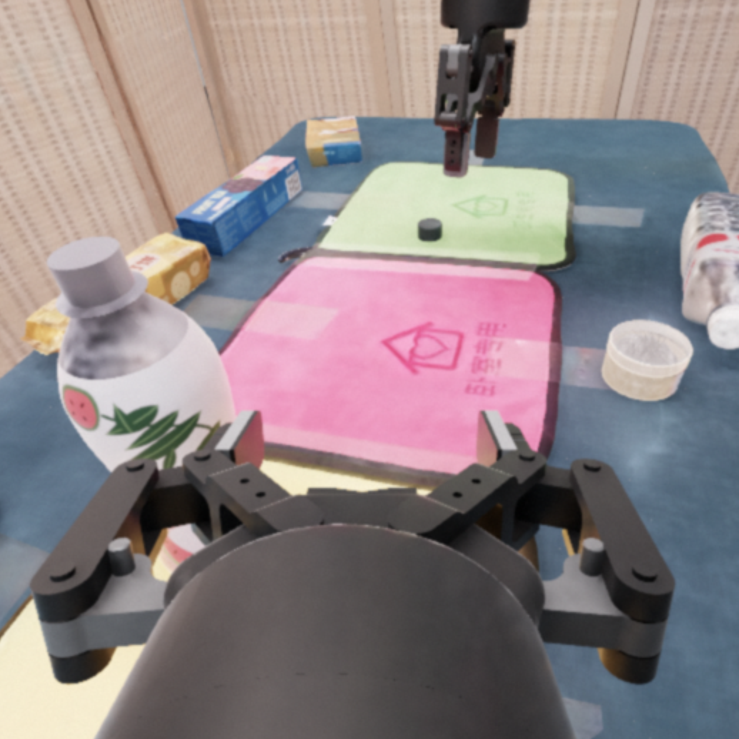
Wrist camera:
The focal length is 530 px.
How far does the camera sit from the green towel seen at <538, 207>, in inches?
Its depth is about 26.4 inches.
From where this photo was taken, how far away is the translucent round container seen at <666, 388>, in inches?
The depth is 15.6 inches.
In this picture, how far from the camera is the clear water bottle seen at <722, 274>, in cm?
Somewhere near 43.0 centimetres.
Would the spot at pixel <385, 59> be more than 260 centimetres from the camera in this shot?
No
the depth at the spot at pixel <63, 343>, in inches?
8.4 inches, roughly.
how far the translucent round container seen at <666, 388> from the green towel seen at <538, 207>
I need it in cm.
I get 35.2 centimetres.
